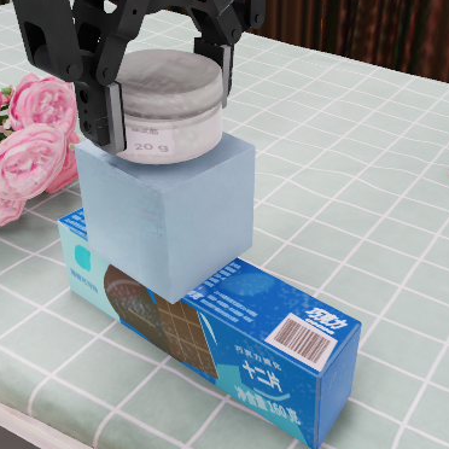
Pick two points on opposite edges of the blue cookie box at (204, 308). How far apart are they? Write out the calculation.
Actual size ≈ 7.4 cm
Edge pixels: (173, 357), (237, 257)
Apparent size = √((237 - 173)² + (357 - 257)²) = 119 px
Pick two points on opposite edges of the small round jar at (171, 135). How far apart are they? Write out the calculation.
Actual size ≈ 5.0 cm
Edge pixels: (126, 141), (221, 129)
Apparent size = √((221 - 126)² + (141 - 129)²) = 96 px
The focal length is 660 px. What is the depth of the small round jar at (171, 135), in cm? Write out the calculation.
Distance from the camera = focal length × actual size / apparent size = 660 × 5.0 / 96 = 34.4 cm
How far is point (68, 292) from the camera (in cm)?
45.8
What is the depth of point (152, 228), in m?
0.350
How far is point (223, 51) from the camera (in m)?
0.359
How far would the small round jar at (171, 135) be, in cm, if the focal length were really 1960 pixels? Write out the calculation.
Distance from the camera = focal length × actual size / apparent size = 1960 × 5.0 / 96 = 102.1 cm
